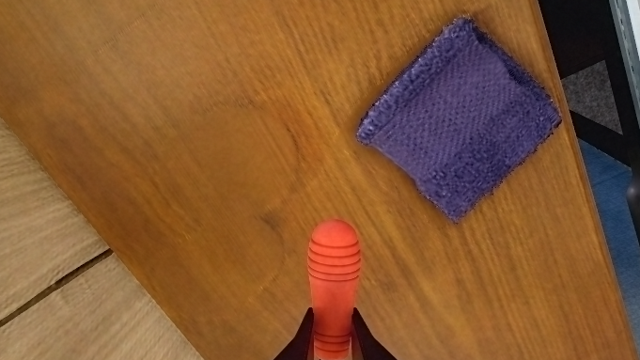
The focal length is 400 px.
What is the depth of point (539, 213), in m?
0.304
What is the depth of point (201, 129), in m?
0.276
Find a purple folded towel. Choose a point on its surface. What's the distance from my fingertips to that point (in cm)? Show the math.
Where the fingertips would meet: at (334, 319), depth: about 19.4 cm
Purple folded towel: at (428, 132), depth: about 26.2 cm
Forward = object depth - fingertip depth = 26.2 - 19.4 = 6.8 cm
Right of the fingertips: about 6.3 cm
Down from the fingertips: about -9.3 cm
Straight-line distance = sqrt(forward^2 + right^2 + down^2) = sqrt(6.8^2 + 6.3^2 + (-9.3)^2) = 13.1 cm
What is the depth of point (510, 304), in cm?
33.6
